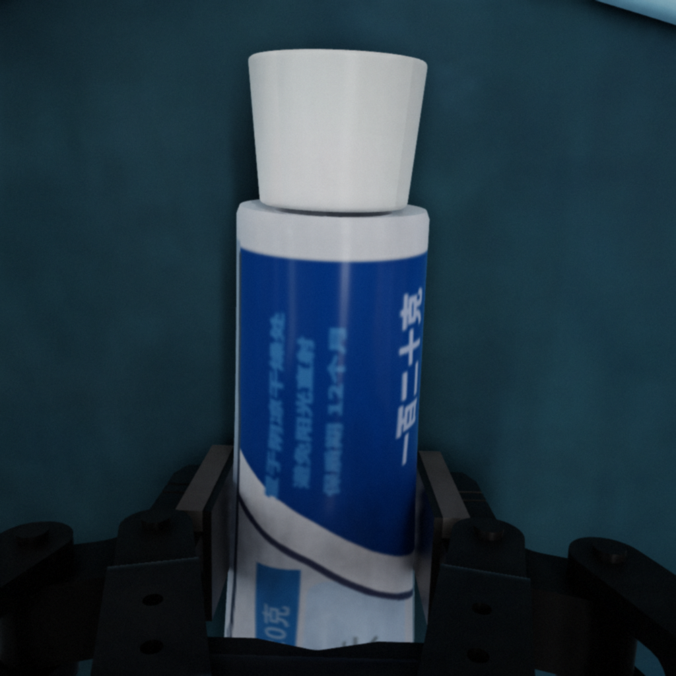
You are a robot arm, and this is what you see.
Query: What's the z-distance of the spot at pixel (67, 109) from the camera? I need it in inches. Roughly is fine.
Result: The camera is 5 inches from the spot at pixel (67, 109).
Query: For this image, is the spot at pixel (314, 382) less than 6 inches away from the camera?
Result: yes
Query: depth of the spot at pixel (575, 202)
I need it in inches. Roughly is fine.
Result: Roughly 6 inches from the viewpoint.
